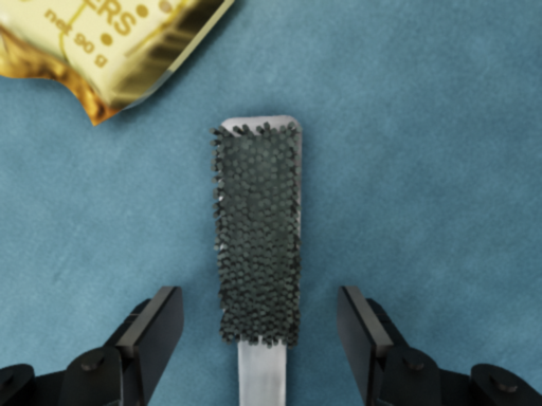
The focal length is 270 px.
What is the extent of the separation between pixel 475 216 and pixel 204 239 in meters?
0.130

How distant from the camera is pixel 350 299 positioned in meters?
0.101

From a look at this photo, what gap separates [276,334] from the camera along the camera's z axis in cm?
10.8

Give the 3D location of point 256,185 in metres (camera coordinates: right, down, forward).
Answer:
(-0.005, -0.006, 0.097)

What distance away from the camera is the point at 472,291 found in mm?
139

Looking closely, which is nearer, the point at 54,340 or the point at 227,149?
the point at 227,149

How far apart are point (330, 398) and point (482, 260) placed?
0.109m

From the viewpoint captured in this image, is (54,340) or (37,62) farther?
(54,340)

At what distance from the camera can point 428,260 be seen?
0.444 ft

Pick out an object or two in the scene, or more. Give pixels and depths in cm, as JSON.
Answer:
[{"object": "grey brush", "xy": [259, 289], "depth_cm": 10.6}]

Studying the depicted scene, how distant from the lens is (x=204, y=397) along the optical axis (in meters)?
0.153

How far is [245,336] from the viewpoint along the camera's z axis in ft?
0.352

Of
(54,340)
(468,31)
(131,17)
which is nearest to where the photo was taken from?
(131,17)

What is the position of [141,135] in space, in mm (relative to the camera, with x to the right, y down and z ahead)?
(-58, -30, 124)

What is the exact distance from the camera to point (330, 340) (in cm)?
14.5

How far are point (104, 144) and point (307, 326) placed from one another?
0.133 metres

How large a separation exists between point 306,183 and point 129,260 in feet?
0.312

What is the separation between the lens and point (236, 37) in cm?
11.5
